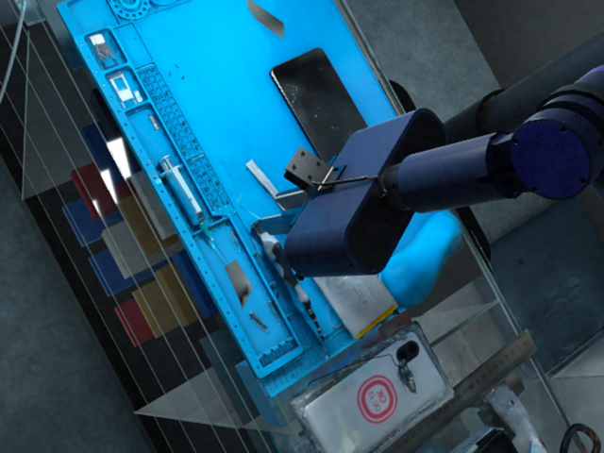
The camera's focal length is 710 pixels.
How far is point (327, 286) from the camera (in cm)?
74.1
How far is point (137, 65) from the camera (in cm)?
72.3
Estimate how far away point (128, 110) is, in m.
0.703
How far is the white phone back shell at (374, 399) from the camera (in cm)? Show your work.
Actual size: about 7.2 cm
Opposite edges: (354, 371), (395, 428)
Size in pixels = sqrt((395 - 354)^2 + (428 - 371)^2) = 70 px
Depth = focal length * actual size / size in pixels = 710 * 7.2 / 70 = 73.0 cm
